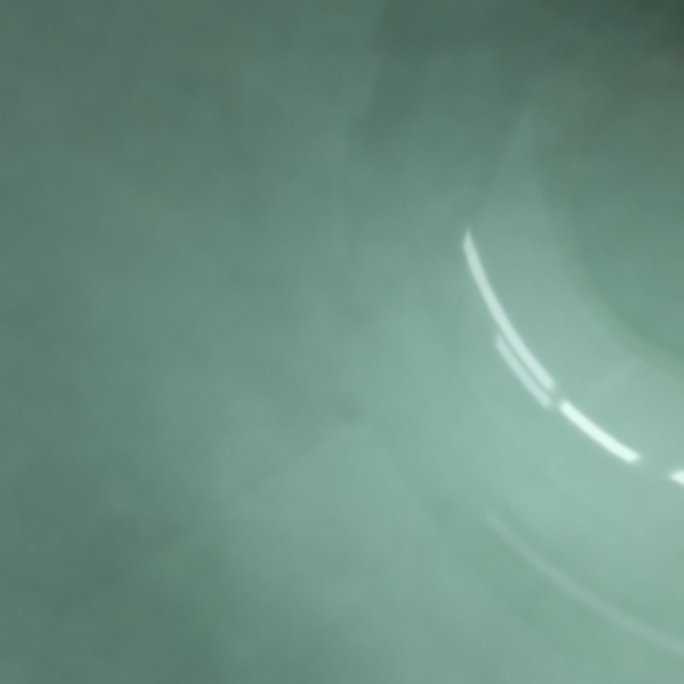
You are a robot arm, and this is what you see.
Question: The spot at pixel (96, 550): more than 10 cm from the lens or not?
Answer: No.

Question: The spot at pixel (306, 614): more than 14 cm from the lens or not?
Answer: No.

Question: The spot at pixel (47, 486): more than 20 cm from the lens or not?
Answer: No.

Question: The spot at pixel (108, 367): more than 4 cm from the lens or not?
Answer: Yes.

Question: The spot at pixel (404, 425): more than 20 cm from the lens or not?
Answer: No.

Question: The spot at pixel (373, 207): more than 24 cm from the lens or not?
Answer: No.

